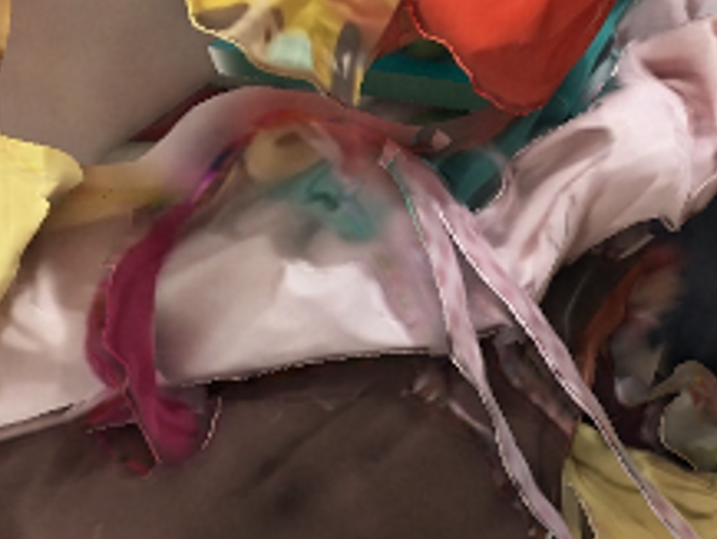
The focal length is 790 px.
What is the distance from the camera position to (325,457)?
372mm

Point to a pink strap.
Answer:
[427, 183]

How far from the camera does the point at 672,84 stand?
13.57 inches

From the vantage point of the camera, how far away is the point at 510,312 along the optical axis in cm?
35.1

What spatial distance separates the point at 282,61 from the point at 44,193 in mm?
136

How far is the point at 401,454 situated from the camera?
373 mm

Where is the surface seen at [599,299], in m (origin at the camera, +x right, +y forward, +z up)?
(0.124, 0.399, -0.016)

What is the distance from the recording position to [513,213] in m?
0.354

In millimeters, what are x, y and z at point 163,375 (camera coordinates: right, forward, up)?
(-74, 378, -43)

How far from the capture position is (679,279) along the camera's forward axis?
450 mm

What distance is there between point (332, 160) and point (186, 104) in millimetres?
250

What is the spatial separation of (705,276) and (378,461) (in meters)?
0.215

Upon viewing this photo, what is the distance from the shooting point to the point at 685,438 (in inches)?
18.20

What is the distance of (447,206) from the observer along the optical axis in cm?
34.0

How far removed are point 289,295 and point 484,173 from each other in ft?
0.317
